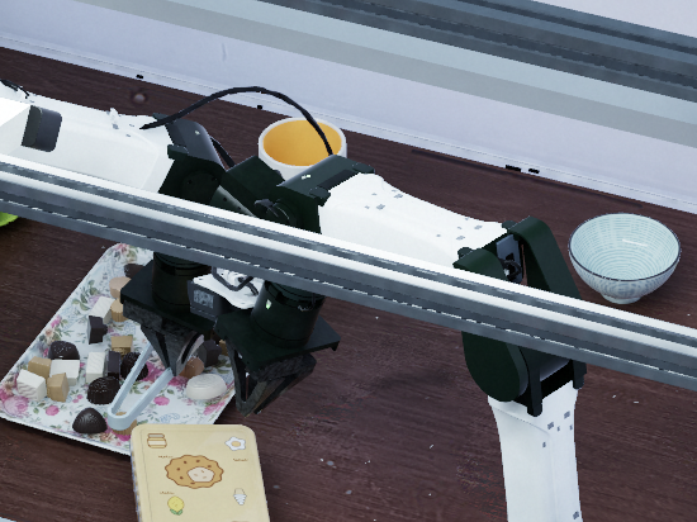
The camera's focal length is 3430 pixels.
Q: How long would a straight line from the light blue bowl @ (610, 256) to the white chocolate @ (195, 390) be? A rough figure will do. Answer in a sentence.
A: Measured in 3D, the distance from the light blue bowl @ (610, 256) to the white chocolate @ (195, 390) is 0.5 metres.
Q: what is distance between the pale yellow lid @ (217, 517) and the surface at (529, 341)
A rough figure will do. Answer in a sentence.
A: A straight line from the pale yellow lid @ (217, 517) to the surface at (529, 341) would be 0.9 metres long.
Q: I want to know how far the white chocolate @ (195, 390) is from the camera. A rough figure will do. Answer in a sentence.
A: The white chocolate @ (195, 390) is at a depth of 3.4 metres.
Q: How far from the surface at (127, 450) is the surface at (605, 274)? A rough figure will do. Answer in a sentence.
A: A string stretched from the surface at (605, 274) to the surface at (127, 450) would measure 0.5 metres.
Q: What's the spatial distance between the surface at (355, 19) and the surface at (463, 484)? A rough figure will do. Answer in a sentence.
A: In the real scene, the surface at (355, 19) and the surface at (463, 484) are separated by 1.1 metres, point to point.
